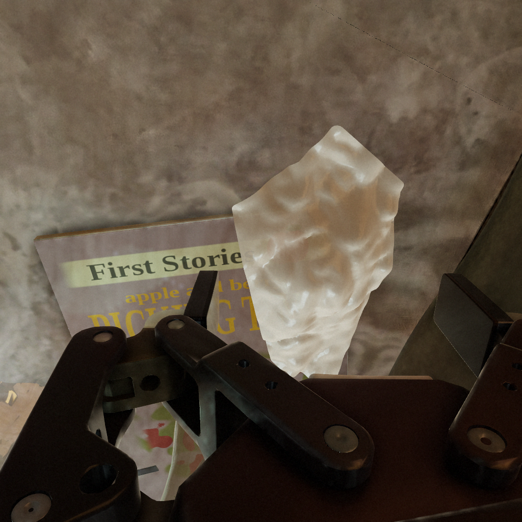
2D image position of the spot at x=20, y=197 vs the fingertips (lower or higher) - Higher.
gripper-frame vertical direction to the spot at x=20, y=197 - Up.
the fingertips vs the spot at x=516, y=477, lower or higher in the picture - Higher.
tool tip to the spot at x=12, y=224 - 0.149 meters.
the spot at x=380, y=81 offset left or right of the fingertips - 0.025 meters to the right.
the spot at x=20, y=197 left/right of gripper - Left.
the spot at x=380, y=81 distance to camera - 0.175 meters.
